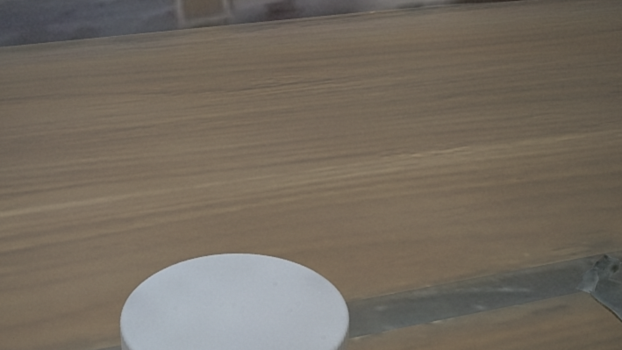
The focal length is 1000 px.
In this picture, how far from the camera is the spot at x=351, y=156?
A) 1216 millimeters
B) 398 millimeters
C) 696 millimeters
B

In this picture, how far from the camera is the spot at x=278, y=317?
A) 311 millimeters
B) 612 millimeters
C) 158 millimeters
C

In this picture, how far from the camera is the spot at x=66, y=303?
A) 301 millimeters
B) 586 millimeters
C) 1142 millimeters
A

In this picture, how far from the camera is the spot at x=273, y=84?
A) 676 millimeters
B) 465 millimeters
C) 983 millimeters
B

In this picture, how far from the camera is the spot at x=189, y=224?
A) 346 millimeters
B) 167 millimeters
A

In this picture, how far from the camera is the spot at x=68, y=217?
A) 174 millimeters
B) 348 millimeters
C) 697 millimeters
B

